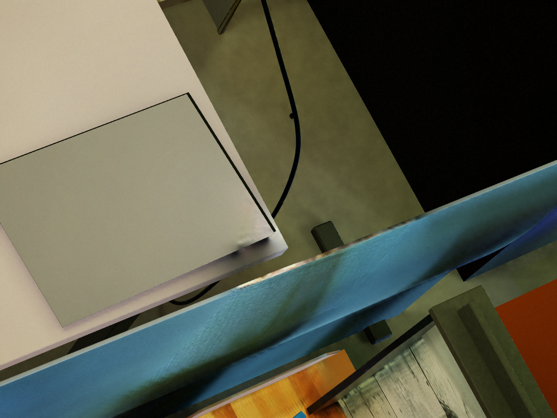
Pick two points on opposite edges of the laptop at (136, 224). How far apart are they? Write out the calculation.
Physical span ≈ 21.1 cm
Opposite edges: (94, 128), (162, 283)
Span in the image = sqrt((162 - 94)^2 + (283 - 128)^2) = 169 px
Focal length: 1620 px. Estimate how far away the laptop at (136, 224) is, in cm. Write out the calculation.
Depth = focal length * physical span / span in the image = 1620 * 21.1 / 169 = 202.3 cm
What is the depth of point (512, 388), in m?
1.769
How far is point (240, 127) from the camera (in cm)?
288.3
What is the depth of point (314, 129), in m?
2.934
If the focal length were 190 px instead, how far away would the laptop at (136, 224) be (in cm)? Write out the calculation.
Depth = focal length * physical span / span in the image = 190 * 21.1 / 169 = 23.7 cm
